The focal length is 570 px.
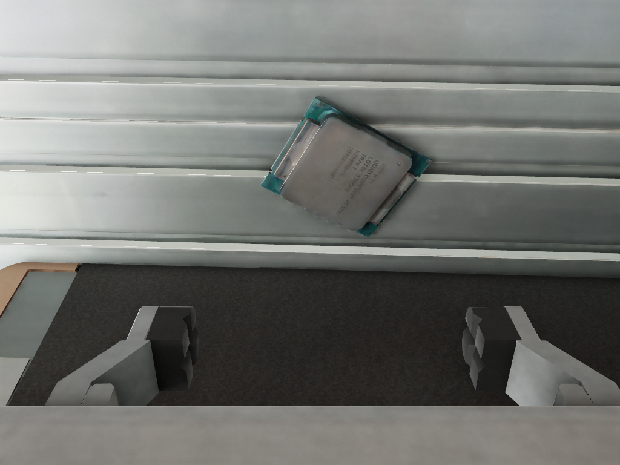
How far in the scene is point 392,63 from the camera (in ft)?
0.657

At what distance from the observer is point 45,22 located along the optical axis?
0.642 feet

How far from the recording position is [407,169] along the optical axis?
22.1 centimetres

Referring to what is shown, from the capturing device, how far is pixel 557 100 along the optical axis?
207 millimetres

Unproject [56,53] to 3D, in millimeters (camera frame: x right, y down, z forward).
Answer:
(-90, -63, 202)

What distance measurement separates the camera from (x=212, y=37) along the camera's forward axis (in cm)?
19.7

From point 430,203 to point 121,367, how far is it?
0.145 metres

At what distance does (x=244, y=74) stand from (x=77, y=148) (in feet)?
0.242

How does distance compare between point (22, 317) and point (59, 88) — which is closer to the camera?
point (59, 88)

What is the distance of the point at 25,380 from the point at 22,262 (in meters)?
0.071

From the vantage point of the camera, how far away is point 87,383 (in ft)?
0.431

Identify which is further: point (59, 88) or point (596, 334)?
point (596, 334)

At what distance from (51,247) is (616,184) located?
0.802 ft

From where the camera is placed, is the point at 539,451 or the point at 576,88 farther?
the point at 576,88

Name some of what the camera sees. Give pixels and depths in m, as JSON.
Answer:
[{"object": "cpu", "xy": [333, 167], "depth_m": 0.222}]

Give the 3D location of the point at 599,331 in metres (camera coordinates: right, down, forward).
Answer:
(0.119, 0.041, 0.234)

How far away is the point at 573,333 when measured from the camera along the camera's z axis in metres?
0.233

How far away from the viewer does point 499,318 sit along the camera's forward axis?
0.155 meters
